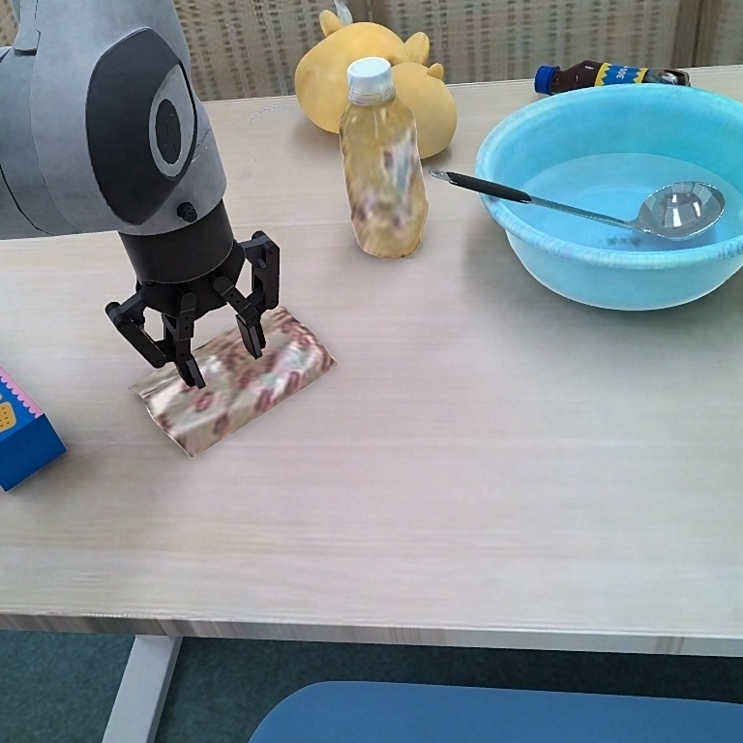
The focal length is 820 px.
- How wide is the bottle at (379, 133) where the fingers would close on it? Use centimeters. Just the number.
= 7.1
- Depth reading at the bottle at (379, 133)? Use centimeters. Just the number.
= 69.4
